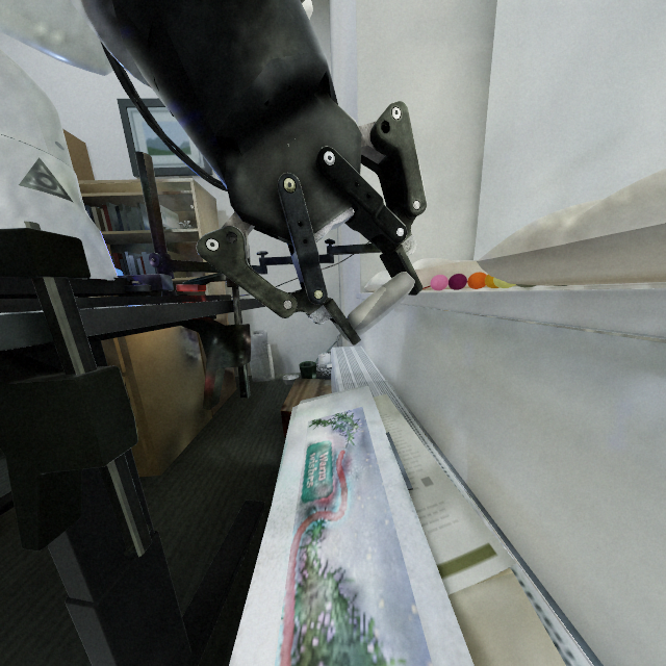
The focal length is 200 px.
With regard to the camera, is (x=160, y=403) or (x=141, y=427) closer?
(x=141, y=427)

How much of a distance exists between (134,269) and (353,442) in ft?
6.35

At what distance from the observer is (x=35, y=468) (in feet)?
0.43

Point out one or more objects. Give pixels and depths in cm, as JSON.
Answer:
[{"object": "cream tufted cushion", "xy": [573, 236], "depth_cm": 13.4}]

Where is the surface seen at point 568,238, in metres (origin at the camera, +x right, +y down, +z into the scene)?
(0.164, -0.066, 0.137)

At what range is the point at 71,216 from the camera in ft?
0.80

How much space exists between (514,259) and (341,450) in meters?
0.25

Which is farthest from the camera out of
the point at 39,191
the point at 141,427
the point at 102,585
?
the point at 141,427

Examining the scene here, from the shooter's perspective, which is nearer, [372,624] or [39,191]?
[372,624]

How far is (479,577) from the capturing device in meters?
0.11

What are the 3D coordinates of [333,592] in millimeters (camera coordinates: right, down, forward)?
(0, 155, 118)

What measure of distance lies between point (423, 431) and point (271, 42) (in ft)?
1.21

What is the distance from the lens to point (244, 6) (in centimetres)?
6.6

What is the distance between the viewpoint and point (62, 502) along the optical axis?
0.487 ft

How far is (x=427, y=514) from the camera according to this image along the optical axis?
148 mm

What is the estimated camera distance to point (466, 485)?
0.690 ft

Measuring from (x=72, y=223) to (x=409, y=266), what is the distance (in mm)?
399

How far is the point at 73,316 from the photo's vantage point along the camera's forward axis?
0.401 ft
